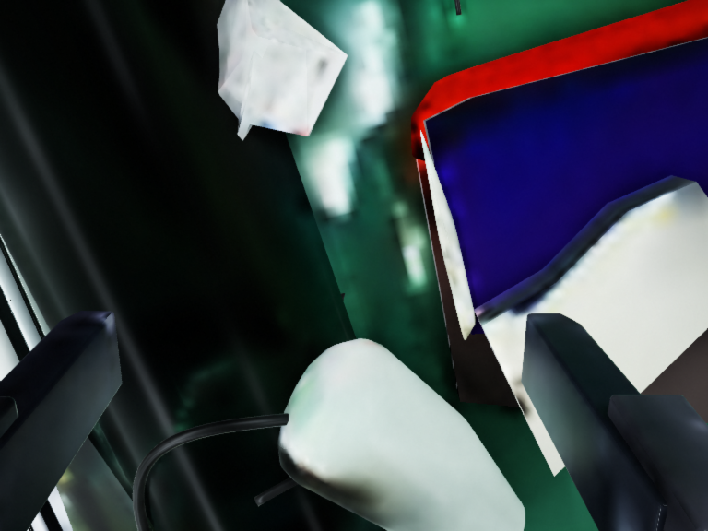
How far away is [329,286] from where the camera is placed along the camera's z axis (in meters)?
0.322

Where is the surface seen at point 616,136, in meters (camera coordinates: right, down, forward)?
(0.122, -0.060, 0.276)

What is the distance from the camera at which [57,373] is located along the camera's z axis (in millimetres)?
95

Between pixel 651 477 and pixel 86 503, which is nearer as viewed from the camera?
pixel 651 477

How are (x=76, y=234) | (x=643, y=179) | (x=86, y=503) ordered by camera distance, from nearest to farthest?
1. (x=76, y=234)
2. (x=643, y=179)
3. (x=86, y=503)

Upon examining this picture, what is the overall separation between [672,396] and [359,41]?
0.247 metres

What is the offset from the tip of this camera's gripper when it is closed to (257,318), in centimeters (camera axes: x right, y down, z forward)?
(-3.8, 0.8, 16.4)

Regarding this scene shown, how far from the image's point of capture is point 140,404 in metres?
0.281

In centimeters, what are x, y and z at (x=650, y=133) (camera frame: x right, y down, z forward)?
(13.8, -6.2, 27.5)

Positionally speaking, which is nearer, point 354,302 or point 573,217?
point 573,217

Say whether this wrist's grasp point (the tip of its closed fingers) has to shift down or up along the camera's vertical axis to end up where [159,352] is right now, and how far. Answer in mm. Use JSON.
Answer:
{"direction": "down", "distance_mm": 22}

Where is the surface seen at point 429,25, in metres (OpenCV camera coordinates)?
(0.037, -0.117, 0.288)

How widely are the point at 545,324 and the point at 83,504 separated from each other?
0.966 ft

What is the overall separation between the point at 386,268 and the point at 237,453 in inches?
4.77

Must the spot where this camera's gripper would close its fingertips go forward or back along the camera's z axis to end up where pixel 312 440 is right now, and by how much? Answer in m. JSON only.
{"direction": "forward", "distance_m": 0.147}

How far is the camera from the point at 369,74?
29.4 cm

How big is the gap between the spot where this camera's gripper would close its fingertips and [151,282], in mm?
165

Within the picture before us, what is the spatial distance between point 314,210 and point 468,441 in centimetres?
14.2

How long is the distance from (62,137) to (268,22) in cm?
10.6

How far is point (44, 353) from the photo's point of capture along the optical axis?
0.101 metres

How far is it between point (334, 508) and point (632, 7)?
0.957 ft

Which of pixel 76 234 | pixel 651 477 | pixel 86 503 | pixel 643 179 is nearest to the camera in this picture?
pixel 651 477

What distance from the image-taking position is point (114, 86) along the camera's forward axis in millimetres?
247

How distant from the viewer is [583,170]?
11.04 inches

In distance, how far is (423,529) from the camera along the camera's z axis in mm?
290

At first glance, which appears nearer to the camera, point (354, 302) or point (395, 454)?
point (395, 454)

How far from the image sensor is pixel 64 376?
0.097 m
